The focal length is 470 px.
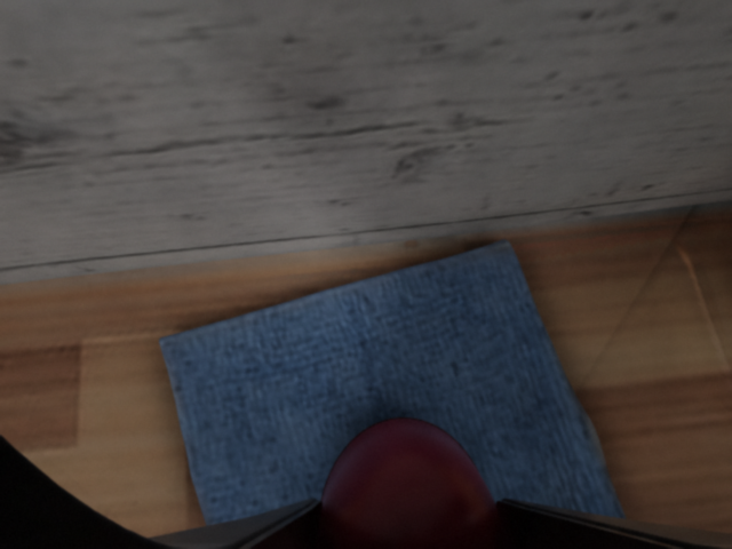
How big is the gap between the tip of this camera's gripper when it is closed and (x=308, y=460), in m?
0.032

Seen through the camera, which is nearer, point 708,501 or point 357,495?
point 357,495

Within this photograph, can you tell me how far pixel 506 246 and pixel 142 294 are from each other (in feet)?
0.360

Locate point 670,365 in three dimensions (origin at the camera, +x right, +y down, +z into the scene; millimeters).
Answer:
(89, 26, 138)

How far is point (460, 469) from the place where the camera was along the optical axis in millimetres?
88

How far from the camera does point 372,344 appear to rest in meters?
0.131

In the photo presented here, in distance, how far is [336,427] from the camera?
12.5 centimetres

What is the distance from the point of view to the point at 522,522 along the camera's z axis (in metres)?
0.083

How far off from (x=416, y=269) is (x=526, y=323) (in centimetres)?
3.4

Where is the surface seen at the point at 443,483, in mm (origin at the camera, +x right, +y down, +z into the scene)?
(13, 36, 81)

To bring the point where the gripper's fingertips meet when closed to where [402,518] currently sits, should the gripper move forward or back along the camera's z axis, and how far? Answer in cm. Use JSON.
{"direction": "back", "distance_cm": 2.7}

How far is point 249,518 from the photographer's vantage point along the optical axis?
6.3cm

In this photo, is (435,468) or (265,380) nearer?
(435,468)

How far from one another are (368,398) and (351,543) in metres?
0.051

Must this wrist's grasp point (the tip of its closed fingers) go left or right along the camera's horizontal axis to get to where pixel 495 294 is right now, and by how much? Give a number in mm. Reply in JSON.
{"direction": "right", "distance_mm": 29}

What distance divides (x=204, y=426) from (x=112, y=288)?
5.3cm

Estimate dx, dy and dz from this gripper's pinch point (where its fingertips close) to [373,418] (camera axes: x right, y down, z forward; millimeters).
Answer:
(-6, -14, 24)

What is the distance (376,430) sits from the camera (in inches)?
4.35

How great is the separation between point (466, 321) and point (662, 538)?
0.085 metres

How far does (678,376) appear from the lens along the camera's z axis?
0.450 ft

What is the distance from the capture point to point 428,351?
0.427 feet

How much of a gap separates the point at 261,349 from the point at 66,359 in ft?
0.194

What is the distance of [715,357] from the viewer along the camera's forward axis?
139 millimetres

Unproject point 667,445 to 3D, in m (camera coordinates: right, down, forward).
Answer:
(0.084, 0.048, 0.132)
